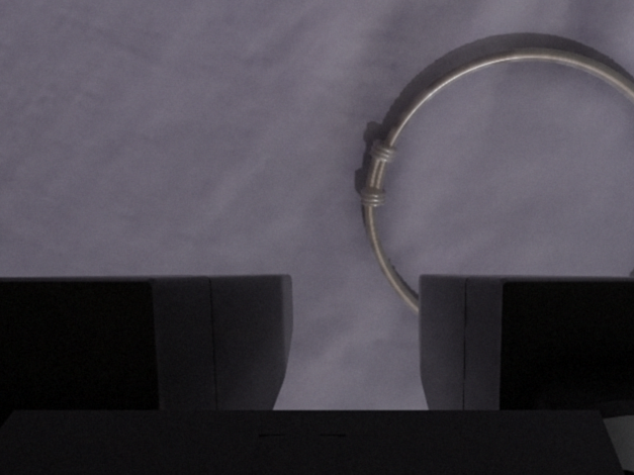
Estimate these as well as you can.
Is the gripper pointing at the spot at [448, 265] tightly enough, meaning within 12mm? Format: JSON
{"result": false}

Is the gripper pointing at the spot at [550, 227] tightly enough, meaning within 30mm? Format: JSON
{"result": false}

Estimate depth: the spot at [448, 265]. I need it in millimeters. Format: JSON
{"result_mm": 244}

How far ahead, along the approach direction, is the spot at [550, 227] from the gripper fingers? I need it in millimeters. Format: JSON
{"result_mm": 59}

